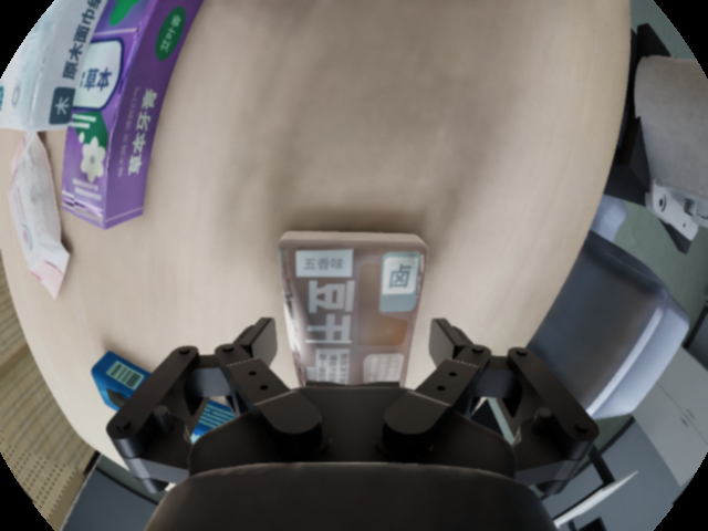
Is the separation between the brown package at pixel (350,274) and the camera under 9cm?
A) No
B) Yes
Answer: A
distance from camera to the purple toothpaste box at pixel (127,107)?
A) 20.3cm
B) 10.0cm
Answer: B
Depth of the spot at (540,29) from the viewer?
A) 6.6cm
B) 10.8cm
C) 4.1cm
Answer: B
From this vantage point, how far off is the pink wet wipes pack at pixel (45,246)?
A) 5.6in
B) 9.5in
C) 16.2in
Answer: A
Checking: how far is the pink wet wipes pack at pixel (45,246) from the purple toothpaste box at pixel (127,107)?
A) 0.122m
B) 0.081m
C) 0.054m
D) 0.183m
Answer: D
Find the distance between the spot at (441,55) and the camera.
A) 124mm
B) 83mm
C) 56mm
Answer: A
